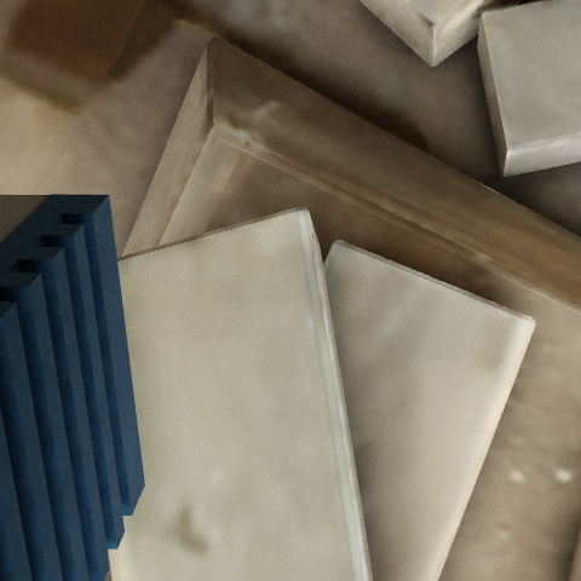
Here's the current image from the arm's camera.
I need the distance between the fingertips and the point at x=150, y=305. Answer: About 3.3 cm straight-line.
gripper pushed 7 cm where it points... still short of the point at x=216, y=51? Yes or no? Answer: Yes
What move in the plane perpendicular to the gripper's axis makes the tool tip face the point at x=216, y=51 head-on? Answer: 2.9 cm left and 0.6 cm up in the gripper's own frame.
